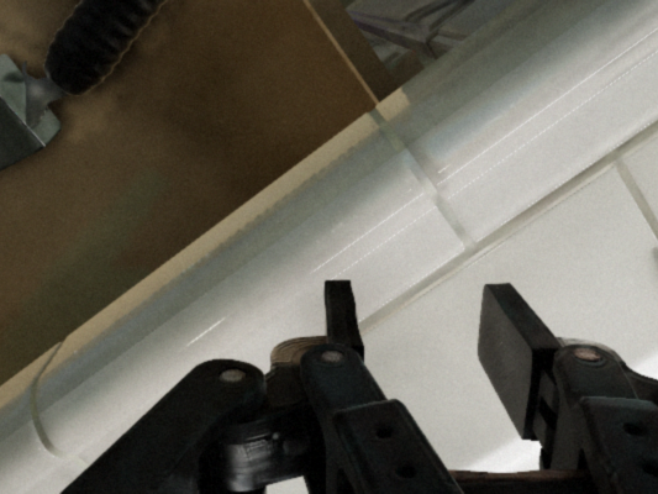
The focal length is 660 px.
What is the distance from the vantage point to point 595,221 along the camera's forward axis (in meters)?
0.207

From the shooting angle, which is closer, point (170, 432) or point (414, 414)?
point (170, 432)

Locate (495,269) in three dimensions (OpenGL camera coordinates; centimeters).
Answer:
(5.3, -0.7, -21.0)

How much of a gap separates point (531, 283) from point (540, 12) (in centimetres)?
8.2

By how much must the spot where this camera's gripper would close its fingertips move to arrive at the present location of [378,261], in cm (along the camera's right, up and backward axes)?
(-0.7, 1.4, -3.5)

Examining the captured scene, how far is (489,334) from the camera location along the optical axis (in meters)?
0.164

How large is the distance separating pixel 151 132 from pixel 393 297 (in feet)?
0.676

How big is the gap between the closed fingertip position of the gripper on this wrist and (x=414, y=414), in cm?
7.0

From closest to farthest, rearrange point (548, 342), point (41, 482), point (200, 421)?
1. point (200, 421)
2. point (548, 342)
3. point (41, 482)

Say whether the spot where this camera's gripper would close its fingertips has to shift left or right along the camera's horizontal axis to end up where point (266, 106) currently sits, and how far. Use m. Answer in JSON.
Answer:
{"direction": "left", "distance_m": 0.057}

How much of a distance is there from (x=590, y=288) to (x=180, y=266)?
0.137 meters

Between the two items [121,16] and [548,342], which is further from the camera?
[121,16]

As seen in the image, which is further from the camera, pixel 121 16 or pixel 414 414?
pixel 121 16

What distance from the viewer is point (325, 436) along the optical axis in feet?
0.345

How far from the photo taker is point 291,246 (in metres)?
0.201

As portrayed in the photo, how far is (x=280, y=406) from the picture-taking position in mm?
117

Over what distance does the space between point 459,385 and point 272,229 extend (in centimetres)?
8.4

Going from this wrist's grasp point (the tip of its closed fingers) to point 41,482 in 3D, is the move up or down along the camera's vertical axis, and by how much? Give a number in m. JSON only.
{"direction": "down", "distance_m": 0.063}

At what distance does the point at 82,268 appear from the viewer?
0.387 metres

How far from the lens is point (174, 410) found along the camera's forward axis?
10.6 cm

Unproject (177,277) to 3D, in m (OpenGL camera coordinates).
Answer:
(-0.051, -0.010, -0.220)

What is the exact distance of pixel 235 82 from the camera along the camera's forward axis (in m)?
0.355

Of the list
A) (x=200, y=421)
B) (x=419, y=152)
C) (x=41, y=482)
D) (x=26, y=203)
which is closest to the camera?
(x=200, y=421)

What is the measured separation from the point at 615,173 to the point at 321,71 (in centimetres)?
19.3

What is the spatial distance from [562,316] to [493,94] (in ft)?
0.255

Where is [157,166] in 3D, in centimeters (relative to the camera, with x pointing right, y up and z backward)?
(-9.6, 4.5, -36.8)

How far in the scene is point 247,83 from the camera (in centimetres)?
35.5
